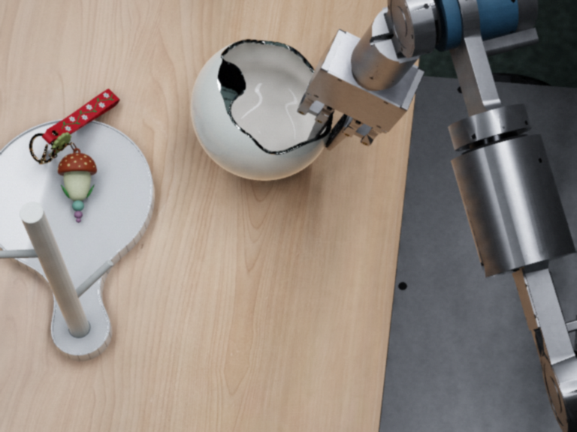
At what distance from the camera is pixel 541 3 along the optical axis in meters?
2.70

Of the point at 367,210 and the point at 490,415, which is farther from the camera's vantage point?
the point at 490,415

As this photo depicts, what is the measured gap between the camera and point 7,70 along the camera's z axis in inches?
76.42

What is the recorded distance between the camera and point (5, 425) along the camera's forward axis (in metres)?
1.77

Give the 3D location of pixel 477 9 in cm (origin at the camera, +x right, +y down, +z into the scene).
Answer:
(14.3, -15.6, 143.9)

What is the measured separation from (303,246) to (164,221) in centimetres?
13.9

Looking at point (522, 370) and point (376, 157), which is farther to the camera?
point (522, 370)

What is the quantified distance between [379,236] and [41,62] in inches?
15.64

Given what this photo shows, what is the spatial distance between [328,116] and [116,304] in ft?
0.92

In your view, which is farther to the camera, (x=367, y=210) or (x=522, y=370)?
(x=522, y=370)

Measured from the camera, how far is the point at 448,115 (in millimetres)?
2244

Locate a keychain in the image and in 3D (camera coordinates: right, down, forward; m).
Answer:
[76, 179], at (-0.204, -0.035, 1.837)

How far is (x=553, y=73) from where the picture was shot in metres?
2.65

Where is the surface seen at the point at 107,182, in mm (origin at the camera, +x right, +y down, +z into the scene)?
(-177, -33, 1862)

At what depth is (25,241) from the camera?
1838 millimetres

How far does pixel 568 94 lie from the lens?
88.50 inches

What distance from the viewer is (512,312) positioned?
6.984 feet

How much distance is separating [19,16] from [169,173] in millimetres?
247
